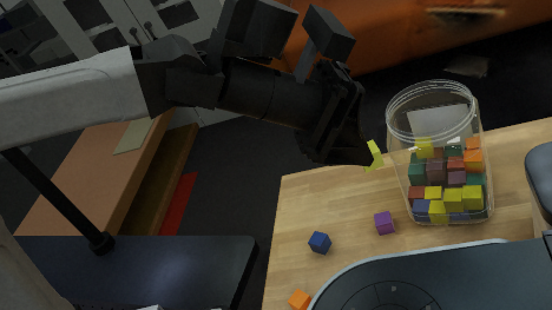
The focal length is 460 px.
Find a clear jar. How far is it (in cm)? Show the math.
Position in the image: (438, 190)
Endpoints: (424, 81), (451, 223)
Span in pixels = √((451 - 424)² + (223 - 81)²) = 145 px
Physical span ≈ 21.6 cm
Distance = focal length × physical span / span in pixels = 460 × 21.6 / 145 = 68.5 cm
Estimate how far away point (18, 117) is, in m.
0.401
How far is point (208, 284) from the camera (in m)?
0.789
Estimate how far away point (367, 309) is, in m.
0.312
